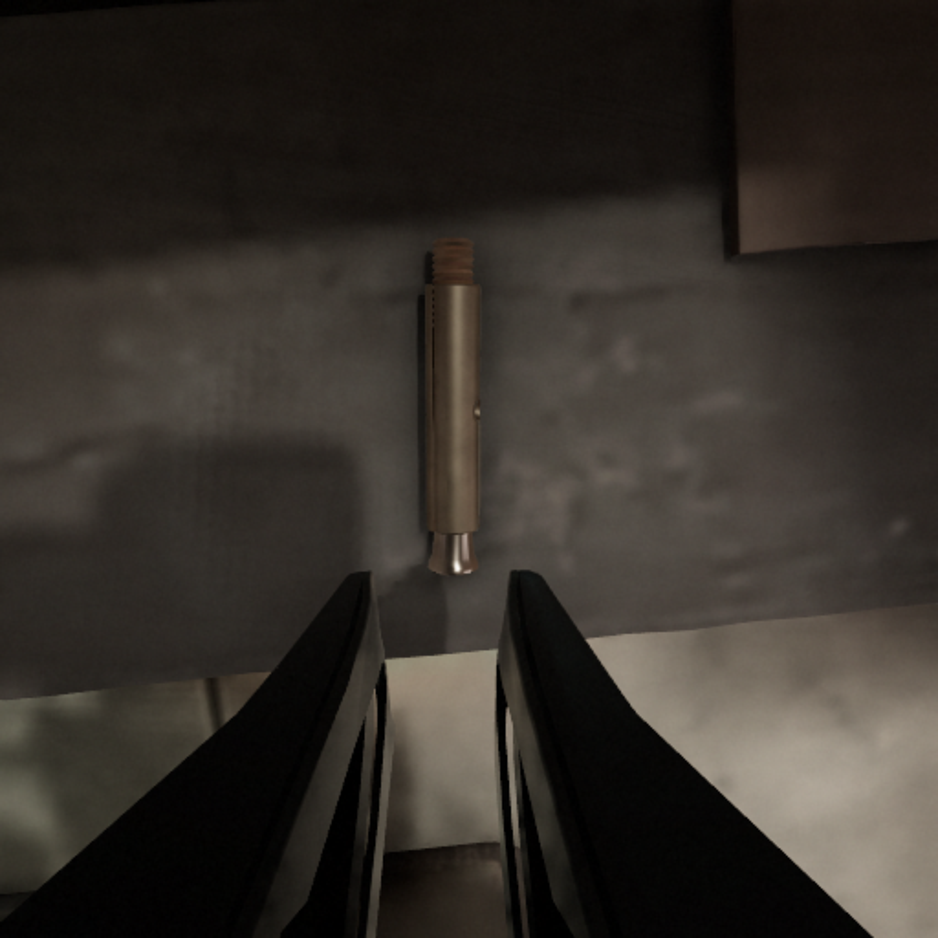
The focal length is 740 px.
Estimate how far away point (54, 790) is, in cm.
23.6
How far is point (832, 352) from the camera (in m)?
0.140
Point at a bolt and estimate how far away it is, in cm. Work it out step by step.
Pixel: (457, 392)
Endpoints: (453, 238), (453, 574)
Size in the image = 574 - 238 = 336 px
Physical size: about 5.9 cm
Distance = focal length * physical size / size in the image = 740 * 5.9 / 336 = 13.0 cm
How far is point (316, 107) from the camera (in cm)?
12.9
